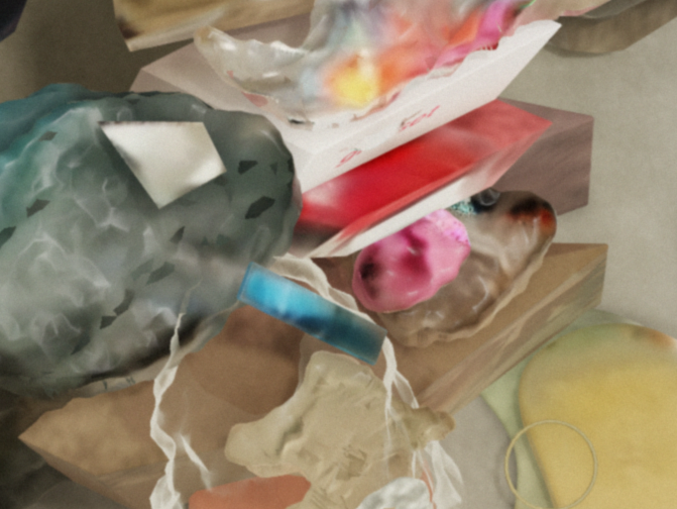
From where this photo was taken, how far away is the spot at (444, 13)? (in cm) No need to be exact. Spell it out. one hundred twenty-eight centimetres
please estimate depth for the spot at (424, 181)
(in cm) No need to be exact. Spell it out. one hundred thirty-seven centimetres
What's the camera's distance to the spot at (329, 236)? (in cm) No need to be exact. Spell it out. one hundred thirty-six centimetres
